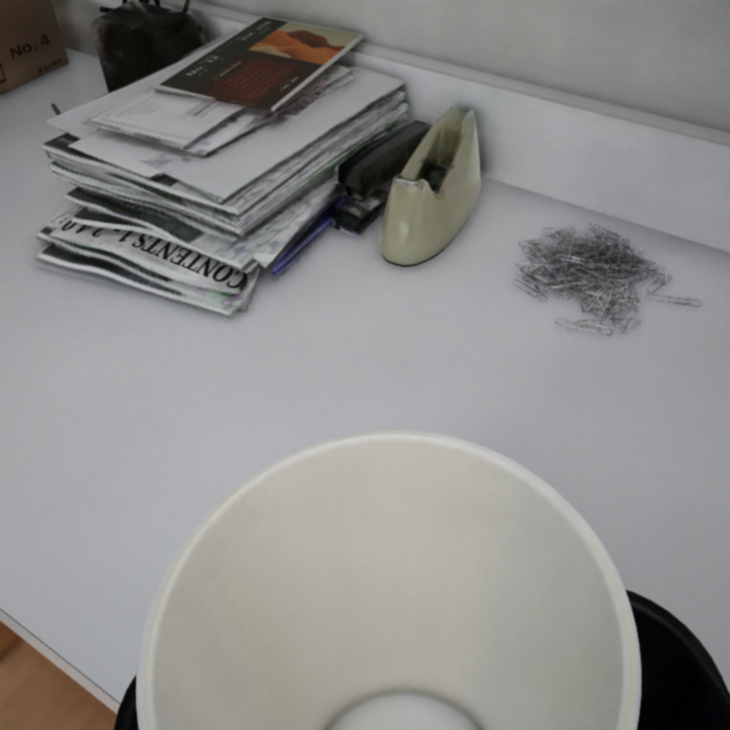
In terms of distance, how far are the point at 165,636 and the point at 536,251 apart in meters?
0.578

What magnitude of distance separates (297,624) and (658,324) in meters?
0.504

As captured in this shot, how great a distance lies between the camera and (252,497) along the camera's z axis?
0.499 feet

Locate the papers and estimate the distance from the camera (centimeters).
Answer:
[168,117], 63.8 centimeters

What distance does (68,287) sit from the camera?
0.635 meters

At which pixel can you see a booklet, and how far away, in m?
(295, 51), 0.734 m

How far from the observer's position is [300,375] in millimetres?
558

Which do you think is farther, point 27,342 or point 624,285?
point 624,285

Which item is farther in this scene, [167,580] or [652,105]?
[652,105]

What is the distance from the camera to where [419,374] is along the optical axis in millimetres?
558

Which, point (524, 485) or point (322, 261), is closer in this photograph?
point (524, 485)

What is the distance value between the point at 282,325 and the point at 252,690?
44.5cm

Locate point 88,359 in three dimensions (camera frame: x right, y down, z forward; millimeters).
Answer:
(-218, -4, 570)

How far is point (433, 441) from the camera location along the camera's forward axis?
0.513 feet

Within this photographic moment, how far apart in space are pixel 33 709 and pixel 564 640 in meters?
0.516

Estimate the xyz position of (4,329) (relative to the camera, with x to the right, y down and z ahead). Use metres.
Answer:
(-0.298, -0.029, 0.595)

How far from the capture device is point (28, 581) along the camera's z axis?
0.434 m

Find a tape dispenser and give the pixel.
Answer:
[429,200]

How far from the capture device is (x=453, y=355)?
574mm

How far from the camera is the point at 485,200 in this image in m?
0.738
